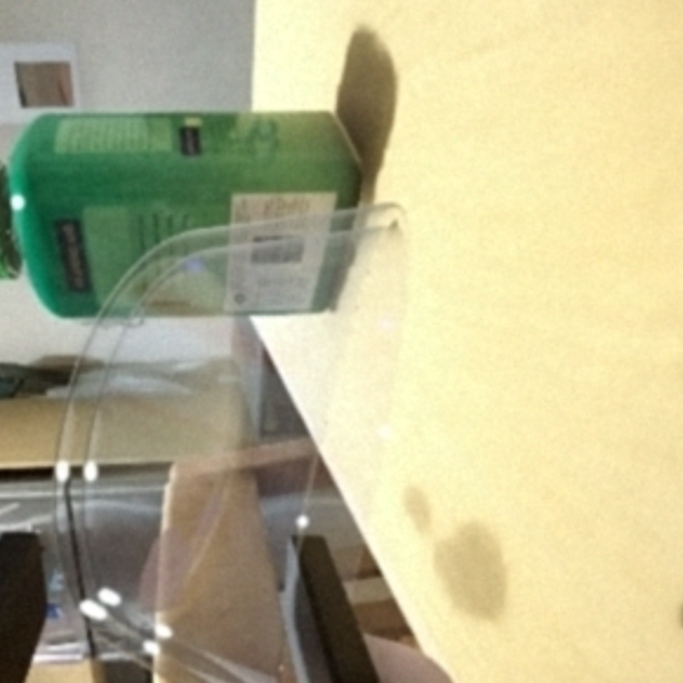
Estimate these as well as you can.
<question>Of the clear bowl seen at (248, 366) and point (587, 646), which sits deeper in the scene?
a. point (587, 646)
b. the clear bowl seen at (248, 366)</question>
<answer>a</answer>
<question>Find the distance between point (17, 599) and the camera.
a. 7.0 cm
b. 14.6 cm
c. 63.2 cm
d. 30.4 cm</question>
<answer>a</answer>
<question>What's the camera depth reading for point (606, 653)?
a. 6.8 cm
b. 12.3 cm</question>
<answer>b</answer>
<question>I'd like the distance from the camera to point (467, 679).
a. 10.7 cm
b. 16.8 cm
c. 26.1 cm
d. 40.8 cm</question>
<answer>b</answer>
<question>quick q: point (512, 330) farther from cam than point (625, 307)?
a. No
b. Yes</question>
<answer>b</answer>
<question>Say the depth of point (406, 502).
a. 21.4 cm
b. 13.2 cm</question>
<answer>a</answer>
